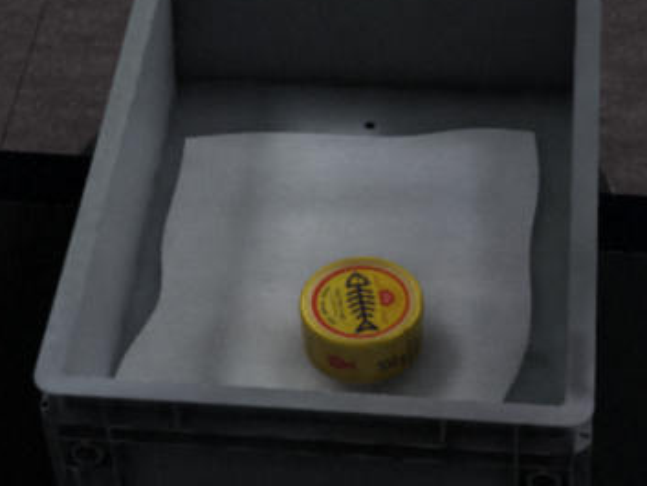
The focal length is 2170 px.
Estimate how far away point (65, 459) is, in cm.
119.7
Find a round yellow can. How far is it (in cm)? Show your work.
Location: (352, 342)
Edges: (361, 257), (361, 385)
Span in the image = 385 - 257 = 128 px
True span ≈ 8.0 cm
Distance = focal length · true span / span in the image = 2170 · 8.0 / 128 = 135.6 cm
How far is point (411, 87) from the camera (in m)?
1.479
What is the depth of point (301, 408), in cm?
113.8
